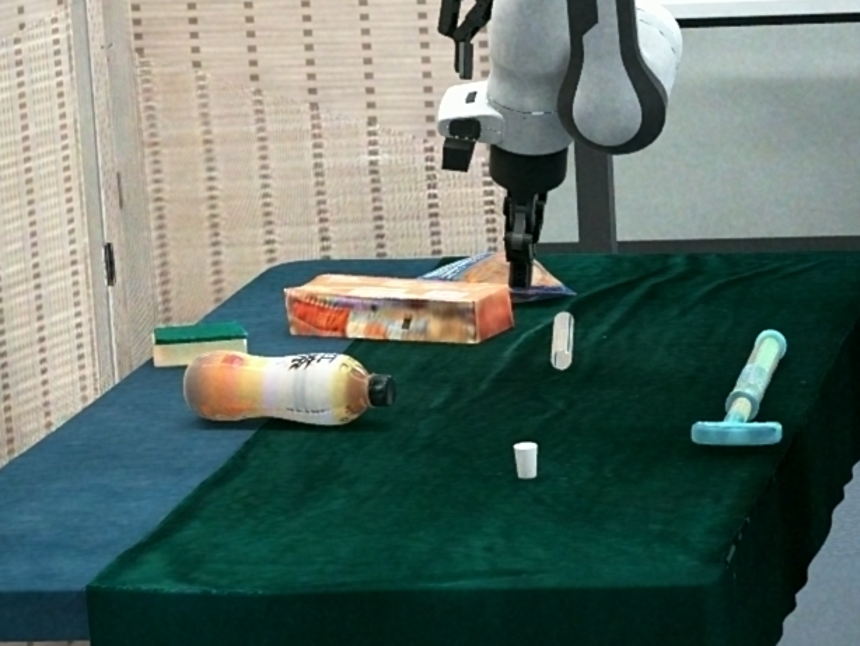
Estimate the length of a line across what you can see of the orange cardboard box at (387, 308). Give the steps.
Actual size ≈ 23.7 cm
Edges: (286, 303), (512, 315)
Size in the image = √((512 − 286)² + (315 − 303)²) = 226 px
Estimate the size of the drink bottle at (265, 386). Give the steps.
Actual size ≈ 18.2 cm
Edges: (183, 385), (368, 389)
Size in the image = √((368 − 183)² + (389 − 385)²) = 185 px
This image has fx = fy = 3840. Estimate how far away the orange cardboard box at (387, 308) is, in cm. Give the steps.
Distance = focal length × actual size ÷ size in the image = 3840 × 23.7 ÷ 226 = 402.7 cm
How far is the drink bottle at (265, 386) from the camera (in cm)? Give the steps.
Distance = focal length × actual size ÷ size in the image = 3840 × 18.2 ÷ 185 = 377.8 cm
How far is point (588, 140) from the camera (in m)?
3.50
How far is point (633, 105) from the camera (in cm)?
347.9
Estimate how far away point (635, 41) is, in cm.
346.7
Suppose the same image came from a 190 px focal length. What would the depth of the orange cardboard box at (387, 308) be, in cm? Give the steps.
Distance = focal length × actual size ÷ size in the image = 190 × 23.7 ÷ 226 = 19.9 cm
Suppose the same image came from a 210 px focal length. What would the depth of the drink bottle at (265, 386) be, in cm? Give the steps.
Distance = focal length × actual size ÷ size in the image = 210 × 18.2 ÷ 185 = 20.7 cm
